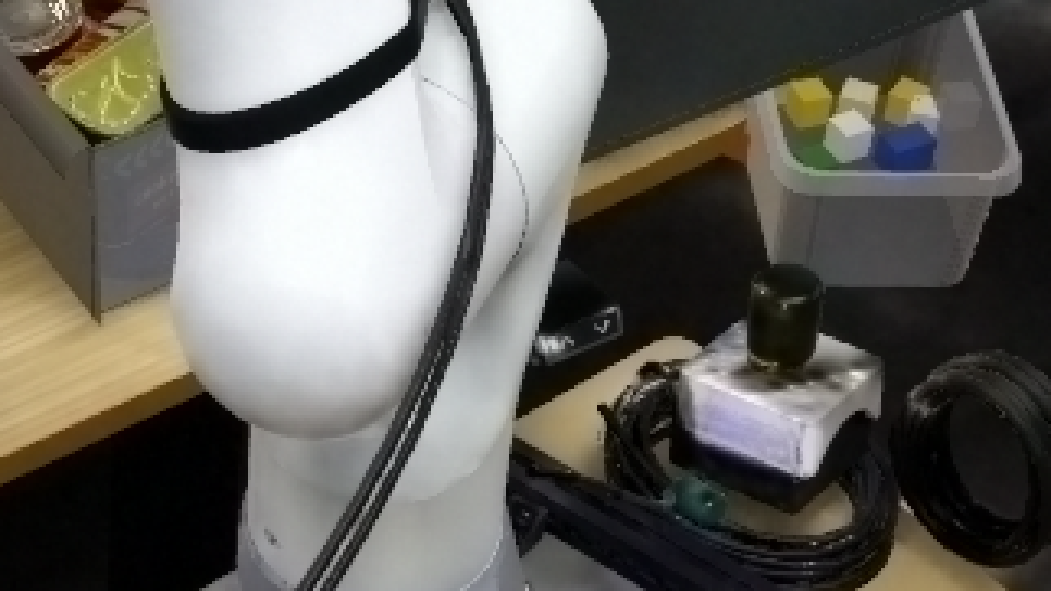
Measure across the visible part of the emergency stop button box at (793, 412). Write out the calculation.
True size: about 9.4 cm
Edge pixels: (711, 339), (851, 464)
Size in the image = sqrt((851 - 711)^2 + (464 - 339)^2) = 188 px
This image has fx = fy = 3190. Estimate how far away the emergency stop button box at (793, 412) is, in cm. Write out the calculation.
Distance = focal length * true size / size in the image = 3190 * 9.4 / 188 = 159.5 cm
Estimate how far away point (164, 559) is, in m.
2.26
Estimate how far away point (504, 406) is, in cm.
131.2
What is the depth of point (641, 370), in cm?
165.9
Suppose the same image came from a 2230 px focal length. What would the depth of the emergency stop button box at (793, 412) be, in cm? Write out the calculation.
Distance = focal length * true size / size in the image = 2230 * 9.4 / 188 = 111.5 cm
